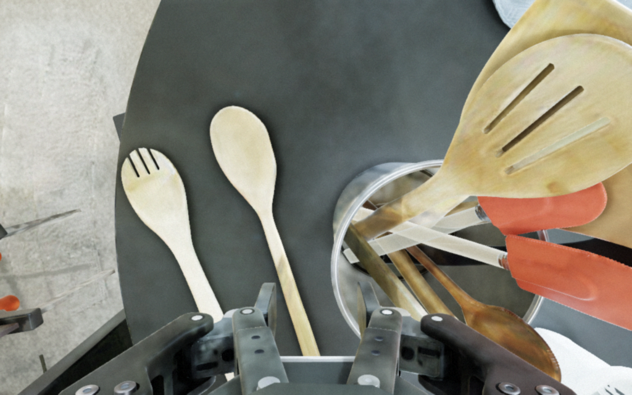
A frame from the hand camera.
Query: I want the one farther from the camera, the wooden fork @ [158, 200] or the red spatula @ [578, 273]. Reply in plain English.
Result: Between the wooden fork @ [158, 200] and the red spatula @ [578, 273], the greater distance from the camera belongs to the wooden fork.
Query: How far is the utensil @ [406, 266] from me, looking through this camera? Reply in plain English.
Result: Seen from the camera, the utensil @ [406, 266] lies at a depth of 12.7 inches.
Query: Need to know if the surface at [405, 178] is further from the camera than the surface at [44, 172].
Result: No.
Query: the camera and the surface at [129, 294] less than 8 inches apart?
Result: No.
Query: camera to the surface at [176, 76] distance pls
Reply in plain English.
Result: The surface at [176, 76] has a depth from the camera of 15.5 inches.
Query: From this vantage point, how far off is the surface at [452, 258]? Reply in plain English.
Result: The depth of the surface at [452, 258] is 11.7 inches.
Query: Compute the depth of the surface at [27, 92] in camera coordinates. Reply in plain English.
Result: The camera sees the surface at [27, 92] at a depth of 44.7 inches.
